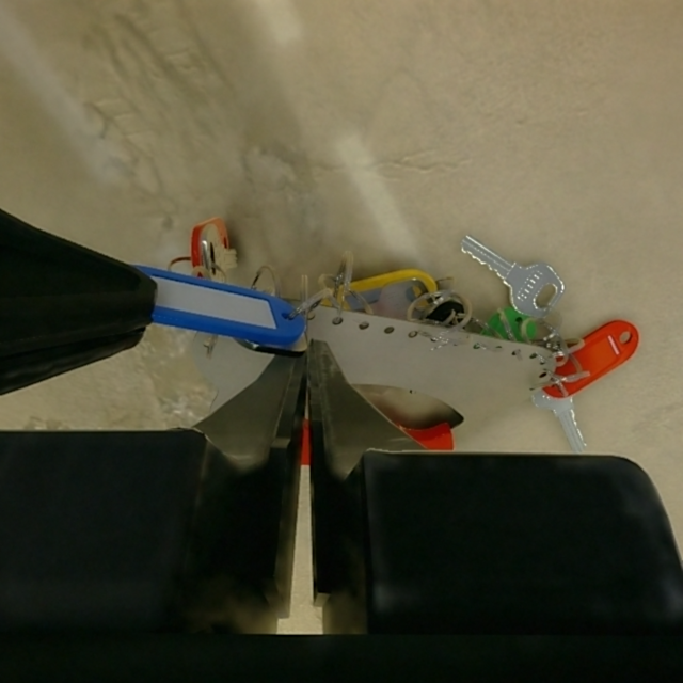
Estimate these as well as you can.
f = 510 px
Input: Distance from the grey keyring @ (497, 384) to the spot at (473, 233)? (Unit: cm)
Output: ~6.4 cm.
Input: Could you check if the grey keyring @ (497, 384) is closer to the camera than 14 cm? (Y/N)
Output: N.
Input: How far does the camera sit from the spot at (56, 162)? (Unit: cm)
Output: ~20.2 cm.
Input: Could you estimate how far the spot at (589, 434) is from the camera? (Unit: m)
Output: ~0.251 m.
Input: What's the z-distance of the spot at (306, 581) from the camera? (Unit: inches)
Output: ~10.9 in.
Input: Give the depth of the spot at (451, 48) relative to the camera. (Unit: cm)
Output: ~19.3 cm.
